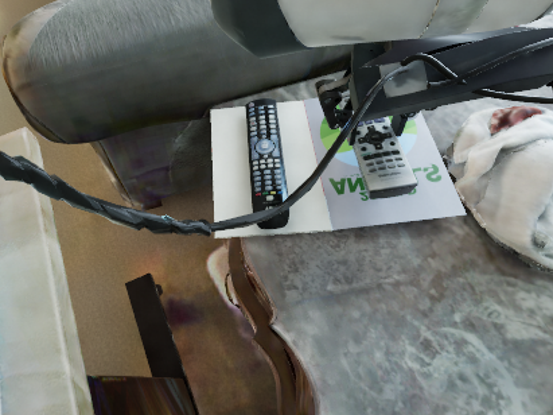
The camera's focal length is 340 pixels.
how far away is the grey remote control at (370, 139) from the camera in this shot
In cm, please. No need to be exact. 46
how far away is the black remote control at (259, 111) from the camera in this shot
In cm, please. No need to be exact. 52
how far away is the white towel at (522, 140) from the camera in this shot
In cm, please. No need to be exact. 48
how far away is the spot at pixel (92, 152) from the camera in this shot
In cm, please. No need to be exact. 116
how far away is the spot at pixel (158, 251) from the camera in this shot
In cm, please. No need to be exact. 102
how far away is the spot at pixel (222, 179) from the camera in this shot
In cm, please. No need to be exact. 49
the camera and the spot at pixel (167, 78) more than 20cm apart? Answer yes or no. yes
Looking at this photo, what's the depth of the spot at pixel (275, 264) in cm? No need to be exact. 45
